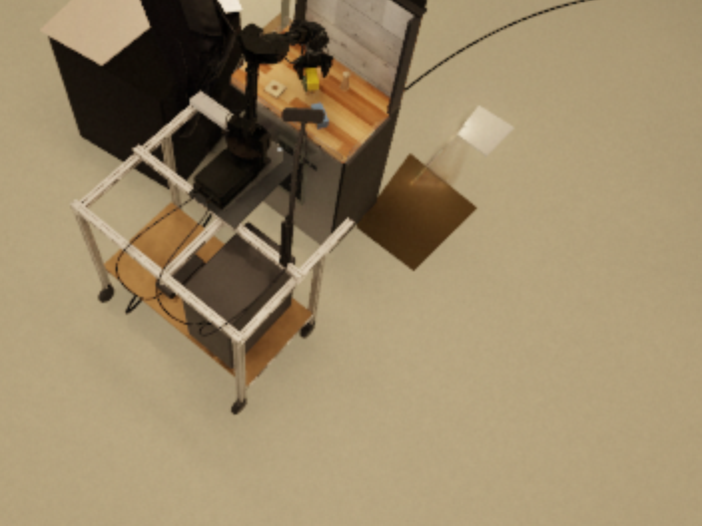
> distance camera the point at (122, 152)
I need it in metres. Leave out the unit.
2.66
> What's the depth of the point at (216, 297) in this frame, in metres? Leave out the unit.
2.04
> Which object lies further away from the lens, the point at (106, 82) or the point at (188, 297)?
point at (106, 82)
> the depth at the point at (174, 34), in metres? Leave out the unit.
2.31
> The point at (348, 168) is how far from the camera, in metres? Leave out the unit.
2.23
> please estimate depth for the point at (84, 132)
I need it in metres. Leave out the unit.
2.70
